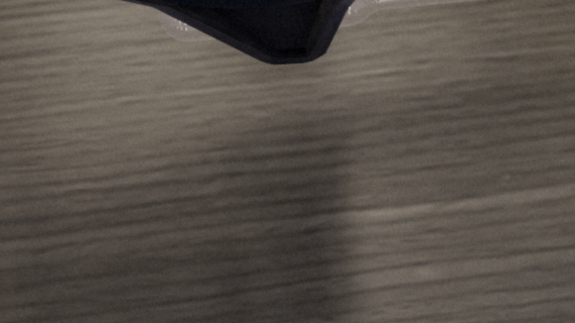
Input: What's the distance to the point at <263, 78> from the camera position? In metres, please. A rough figure will do.
Output: 0.59
Input: What's the distance to the point at <372, 208> from the camera position? In metres, please. A rough figure will do.
Output: 0.58
Input: What's the distance to the point at <421, 222> from the camera position? In metres, please. A rough figure will do.
Output: 0.57
Input: What's the distance to the point at <365, 160> from the camera position? In metres, please. A rough figure will do.
Output: 0.58
Input: What's the distance to the point at <225, 253> from the camera position? In metres, please. A rough figure will do.
Output: 0.57
Input: What's the distance to the point at <547, 295> from the camera position? In metres, please. A rough figure will do.
Output: 0.57
Input: What is the depth value of the point at <121, 104>? In metres, please. A rough figure will do.
Output: 0.59
